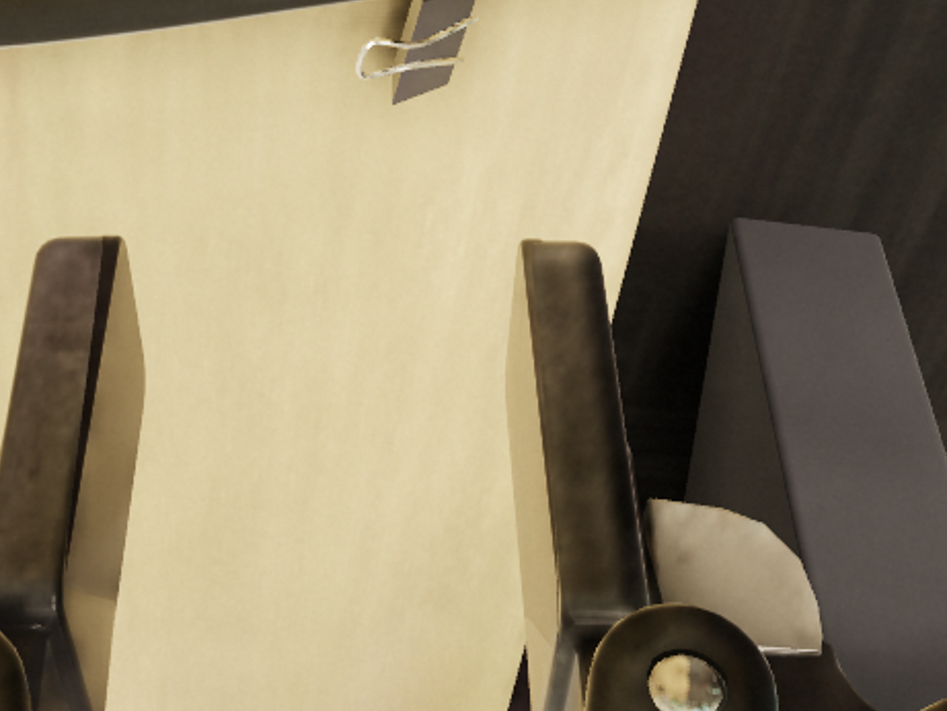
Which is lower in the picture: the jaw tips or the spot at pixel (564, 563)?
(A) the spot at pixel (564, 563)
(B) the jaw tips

(A) the spot at pixel (564, 563)

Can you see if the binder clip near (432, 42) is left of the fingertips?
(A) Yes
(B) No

(B) No

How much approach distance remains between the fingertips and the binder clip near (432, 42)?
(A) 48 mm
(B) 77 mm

(B) 77 mm

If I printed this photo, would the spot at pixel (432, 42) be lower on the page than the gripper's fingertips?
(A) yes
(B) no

(B) no

